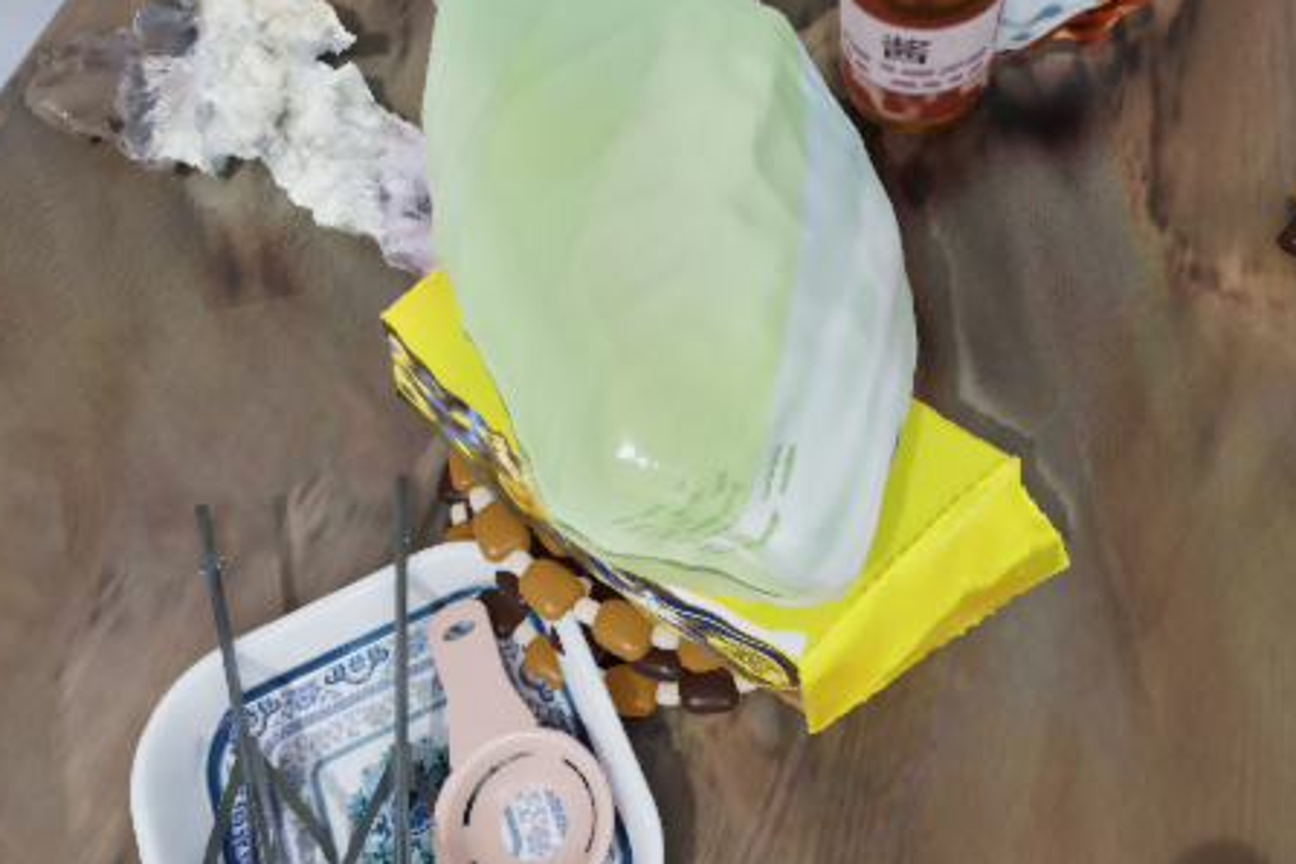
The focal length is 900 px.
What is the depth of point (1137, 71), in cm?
39.4
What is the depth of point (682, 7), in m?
0.225
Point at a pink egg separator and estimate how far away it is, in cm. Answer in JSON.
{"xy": [485, 682], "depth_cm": 29.8}
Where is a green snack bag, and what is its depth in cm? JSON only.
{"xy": [772, 372], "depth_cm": 19.8}
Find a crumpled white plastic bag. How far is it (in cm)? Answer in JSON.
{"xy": [233, 50], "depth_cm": 39.8}
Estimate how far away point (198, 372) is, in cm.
37.1
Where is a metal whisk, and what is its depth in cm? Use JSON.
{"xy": [250, 772], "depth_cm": 28.5}
